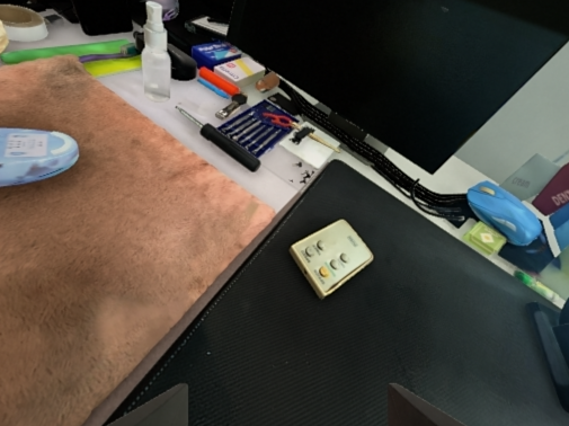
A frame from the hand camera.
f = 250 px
Along its own axes, the gripper should go toward the blue mouse near column 510, row 212 by 31.1 cm to the right and 4.0 cm up.
The sideways and vertical offset from the gripper's axis to pixel column 1, row 30 is 31.6 cm to the left and 24.4 cm up.
Centering the tool tip on pixel column 388, row 327 calls for a sideways translation of 9.1 cm to the right.
